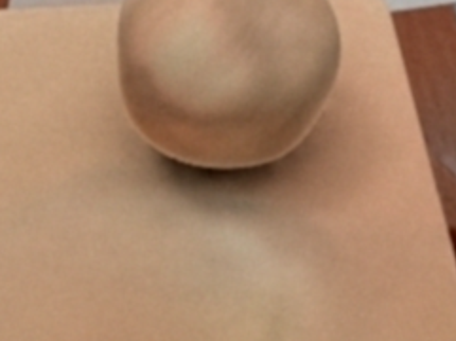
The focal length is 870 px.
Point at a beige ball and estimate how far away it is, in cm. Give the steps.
Pixel: (243, 46)
Endpoints: (117, 48), (340, 48)
Span in pixels = 340 − 117 = 223 px
Physical span ≈ 4.5 cm
Distance = focal length × physical span ÷ span in pixels = 870 × 4.5 ÷ 223 = 17.6 cm
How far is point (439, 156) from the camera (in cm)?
33.1
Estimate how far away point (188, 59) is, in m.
0.164
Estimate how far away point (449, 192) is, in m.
0.318
